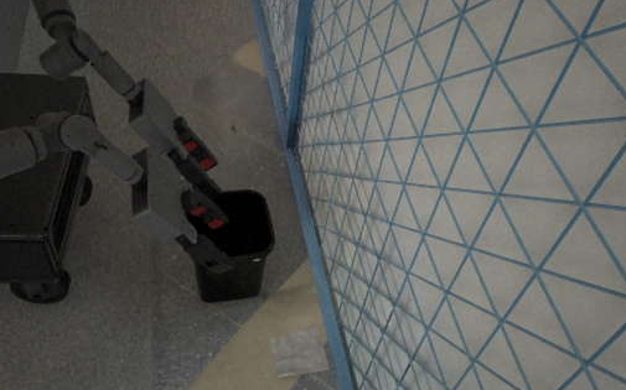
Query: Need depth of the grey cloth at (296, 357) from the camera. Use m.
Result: In this image, the depth of the grey cloth at (296, 357) is roughly 1.52 m.
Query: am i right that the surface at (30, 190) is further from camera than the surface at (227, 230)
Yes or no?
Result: No.
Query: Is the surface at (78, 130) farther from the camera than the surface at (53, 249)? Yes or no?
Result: No.
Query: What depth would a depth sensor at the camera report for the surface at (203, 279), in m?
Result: The depth of the surface at (203, 279) is 1.49 m.
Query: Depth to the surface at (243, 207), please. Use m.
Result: The estimated depth of the surface at (243, 207) from the camera is 1.61 m.
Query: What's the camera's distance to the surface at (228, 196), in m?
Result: The distance between the lens and the surface at (228, 196) is 1.57 m.
